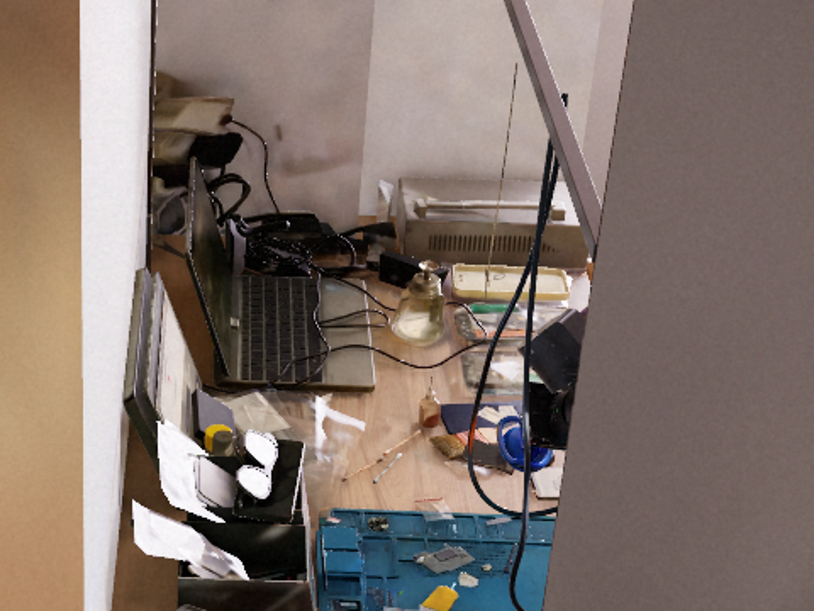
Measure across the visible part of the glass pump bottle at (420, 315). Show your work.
True size ≈ 6.6 cm
Edge pixels: (395, 312), (444, 319)
Apparent size = √((444 − 395)² + (319 − 312)²) = 49 px
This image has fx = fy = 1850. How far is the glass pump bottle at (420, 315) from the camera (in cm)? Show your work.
Depth = focal length × true size / apparent size = 1850 × 6.6 / 49 = 249.2 cm
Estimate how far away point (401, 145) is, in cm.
273.8
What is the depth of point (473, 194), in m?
2.70
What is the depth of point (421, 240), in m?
2.63
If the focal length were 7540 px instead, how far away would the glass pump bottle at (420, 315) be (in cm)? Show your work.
Depth = focal length × true size / apparent size = 7540 × 6.6 / 49 = 1015.6 cm
